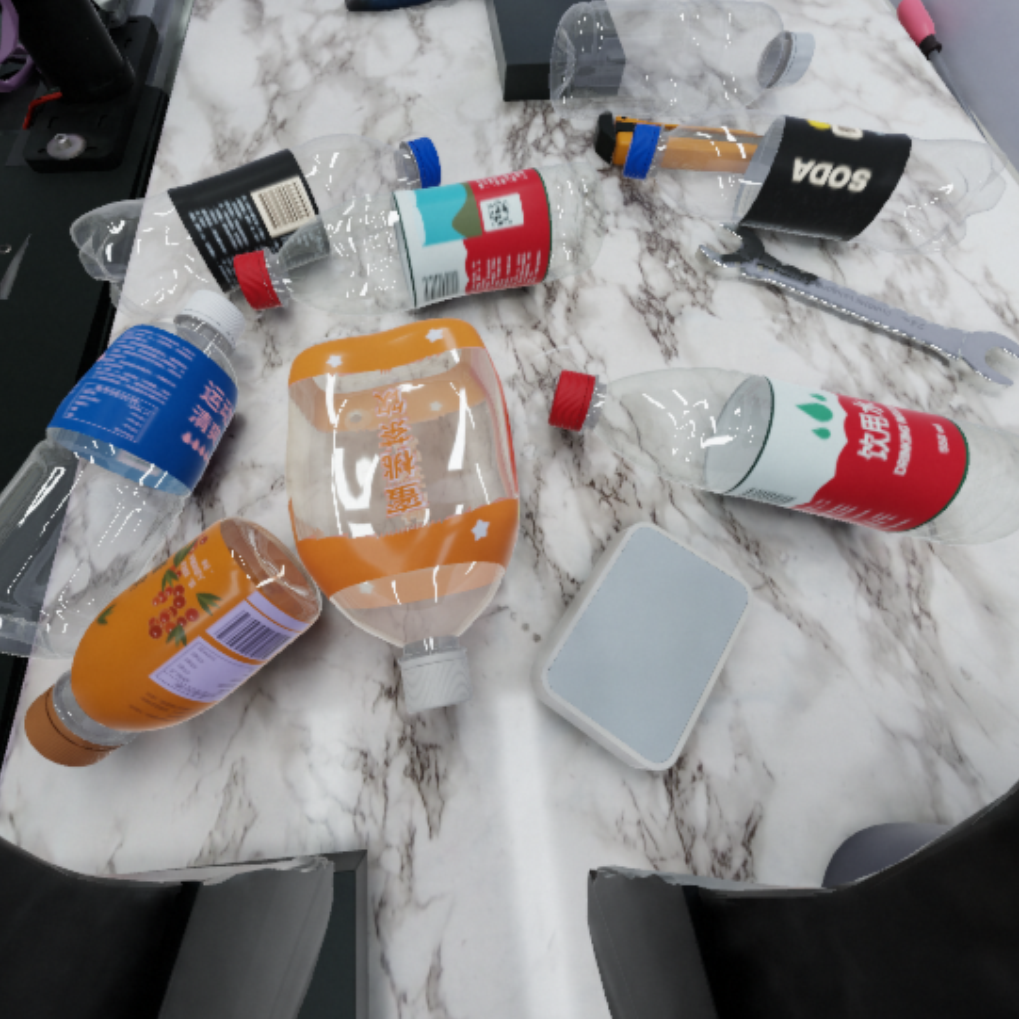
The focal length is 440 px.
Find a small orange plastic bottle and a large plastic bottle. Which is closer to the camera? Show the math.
Small orange plastic bottle: at (161, 645), depth ≈ 16.9 cm
Large plastic bottle: at (405, 473), depth ≈ 20.3 cm
Compare the depths: 16.9 < 20.3
Closer to the camera: small orange plastic bottle
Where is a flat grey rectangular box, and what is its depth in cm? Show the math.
Location: (646, 648)
Opposite edges: (589, 736), (703, 553)
Apparent size = √((703 - 589)² + (736 - 553)²) = 216 px
Real size ≈ 10.8 cm
Distance from the camera = focal length · real size / apparent size = 440 · 10.8 / 216 = 22.0 cm
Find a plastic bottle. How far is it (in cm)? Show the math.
Location: (727, 445)
Opposite edges: (800, 510), (826, 391)
Apparent size = √((826 - 800)² + (510 - 391)²) = 122 px
Real size ≈ 6.0 cm
Distance from the camera = focal length · real size / apparent size = 440 · 6.0 / 122 = 21.6 cm
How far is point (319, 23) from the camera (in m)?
0.427
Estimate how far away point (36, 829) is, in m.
0.203
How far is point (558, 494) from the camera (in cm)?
26.1
